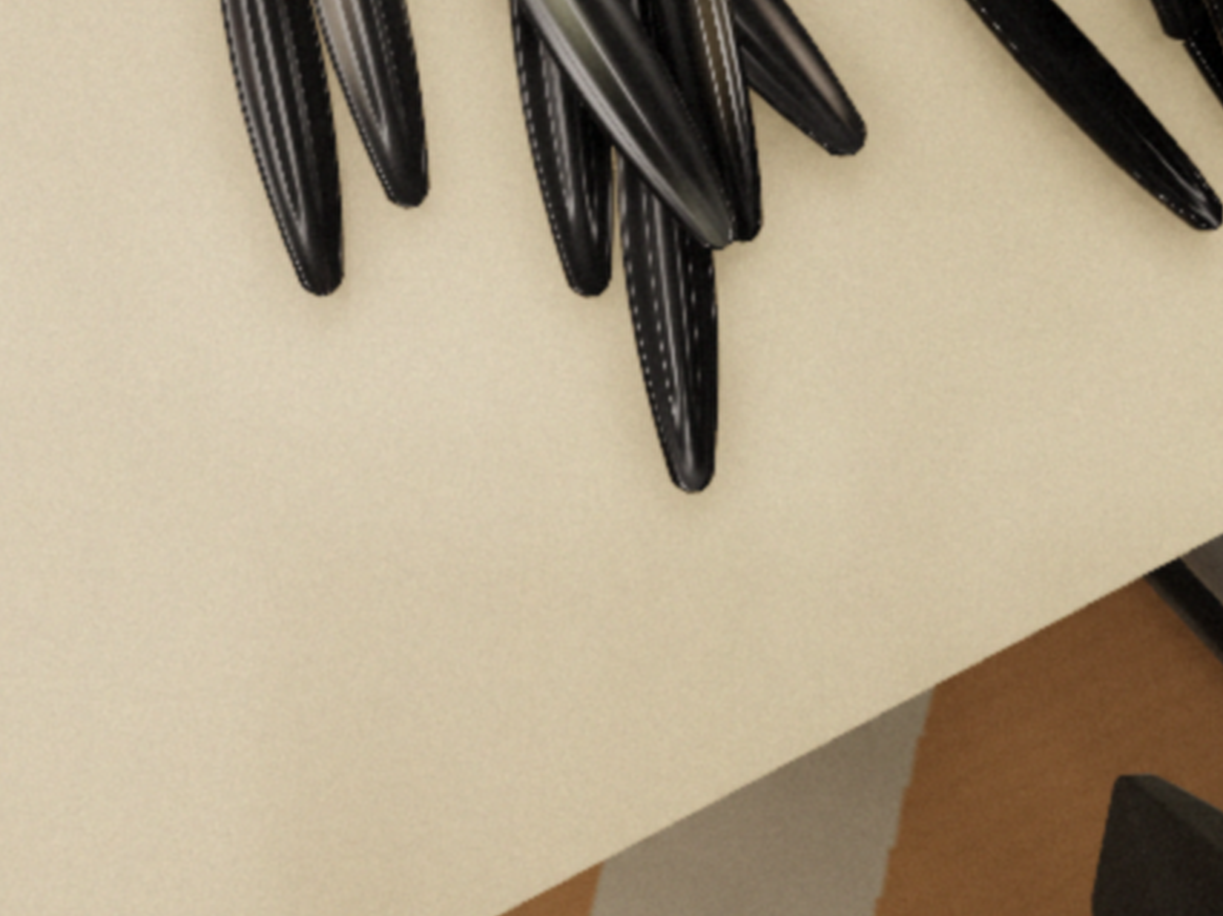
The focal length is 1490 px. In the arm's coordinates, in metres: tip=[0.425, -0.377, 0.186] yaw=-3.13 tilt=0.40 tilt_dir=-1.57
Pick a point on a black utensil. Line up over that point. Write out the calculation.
Black utensil: at (567, 162)
Where the gripper would land: (523, 617)
Offset right in the image ≈ 0.008 m
Offset up in the image ≈ 0.062 m
Image right, in the arm's axes = (cos(yaw), sin(yaw)) = (cos(-3.13), sin(-3.13)) = (-1.000, -0.012)
Image up, in the arm's axes = (-sin(yaw), cos(yaw)) = (0.012, -1.000)
Move = offset right * image right + offset up * image up = 0.008 * (-1.000, -0.012) + 0.062 * (0.012, -1.000) = (-0.007, -0.062) m
Goal = tip + move = (0.425, -0.377) + (-0.007, -0.062) = (0.418, -0.439) m
Distance to move = sqrt((-0.007)^2 + (-0.062)^2) = 0.062 m
Lined up before the move (within 0.02 m)? 0.062 >= 0.02, so no
